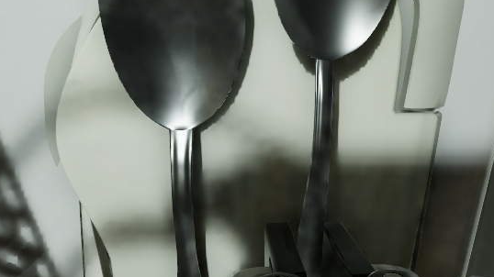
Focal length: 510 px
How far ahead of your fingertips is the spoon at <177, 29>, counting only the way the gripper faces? Something like 0.8cm.
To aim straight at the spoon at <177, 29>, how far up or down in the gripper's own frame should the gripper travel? 7.0cm up relative to the gripper axis.
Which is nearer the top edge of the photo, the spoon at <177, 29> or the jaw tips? The spoon at <177, 29> is nearer the top of the photo than the jaw tips.
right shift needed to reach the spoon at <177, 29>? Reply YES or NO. NO.
